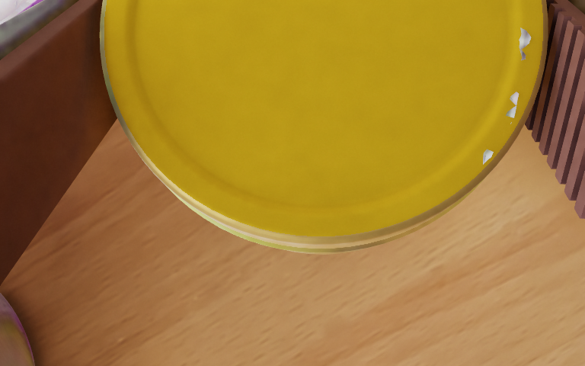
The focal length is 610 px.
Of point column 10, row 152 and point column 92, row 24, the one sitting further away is point column 92, row 24.
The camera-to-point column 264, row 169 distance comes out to 8 centimetres.
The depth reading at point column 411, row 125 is 8 centimetres.
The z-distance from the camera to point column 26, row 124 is 7 centimetres.
